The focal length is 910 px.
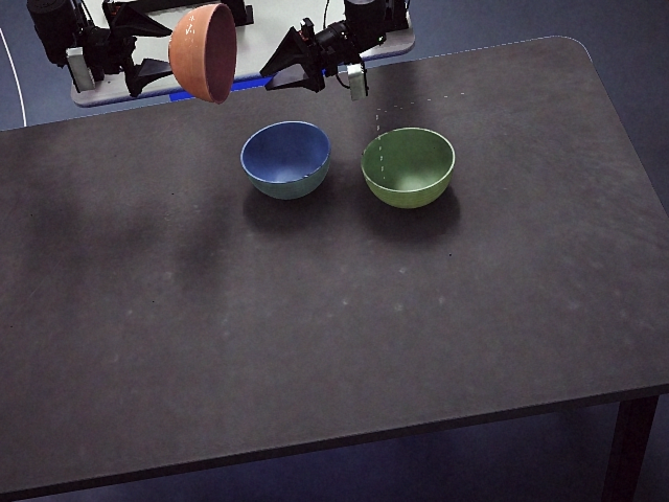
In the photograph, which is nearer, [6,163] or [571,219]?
[571,219]

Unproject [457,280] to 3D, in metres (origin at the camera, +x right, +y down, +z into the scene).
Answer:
(0.181, 0.044, 1.341)

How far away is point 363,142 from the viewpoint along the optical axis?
156.9 cm

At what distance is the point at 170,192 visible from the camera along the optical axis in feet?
5.07

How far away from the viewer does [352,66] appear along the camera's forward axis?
53.87 inches

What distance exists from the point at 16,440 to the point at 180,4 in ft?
3.33

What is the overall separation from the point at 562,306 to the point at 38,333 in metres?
0.78

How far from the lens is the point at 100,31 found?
4.531 ft

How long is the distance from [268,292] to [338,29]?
1.358ft

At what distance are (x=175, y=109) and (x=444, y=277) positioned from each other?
25.67 inches

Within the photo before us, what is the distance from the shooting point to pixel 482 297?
1314 mm

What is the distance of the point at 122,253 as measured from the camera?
1465 mm

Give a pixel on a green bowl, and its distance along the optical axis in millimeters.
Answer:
[421, 186], 1476 millimeters

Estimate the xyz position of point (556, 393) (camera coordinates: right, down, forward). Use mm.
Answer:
(291, 187, 1194)

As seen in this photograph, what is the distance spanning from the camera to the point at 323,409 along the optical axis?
1223 mm

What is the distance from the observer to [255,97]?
1690mm

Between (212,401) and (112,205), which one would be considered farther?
(112,205)

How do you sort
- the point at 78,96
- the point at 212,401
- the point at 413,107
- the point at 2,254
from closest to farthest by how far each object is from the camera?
the point at 212,401 < the point at 2,254 < the point at 413,107 < the point at 78,96

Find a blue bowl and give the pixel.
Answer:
[270,153]

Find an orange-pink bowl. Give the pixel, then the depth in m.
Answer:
(192,65), 1.307 m
